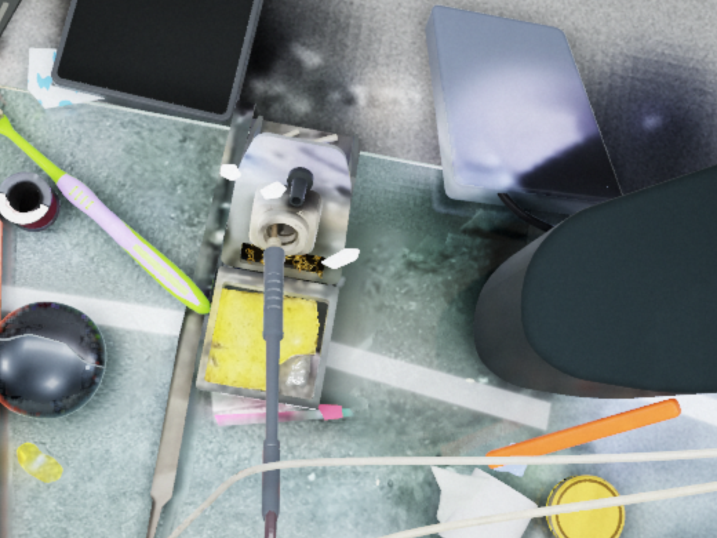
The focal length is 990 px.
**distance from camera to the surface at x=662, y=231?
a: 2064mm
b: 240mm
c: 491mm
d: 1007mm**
c

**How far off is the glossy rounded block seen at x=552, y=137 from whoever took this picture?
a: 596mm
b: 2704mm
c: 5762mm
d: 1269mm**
a

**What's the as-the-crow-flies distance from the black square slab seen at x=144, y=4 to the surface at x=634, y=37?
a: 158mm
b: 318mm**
b

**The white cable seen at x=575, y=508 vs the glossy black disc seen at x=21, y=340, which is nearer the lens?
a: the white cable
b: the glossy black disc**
a

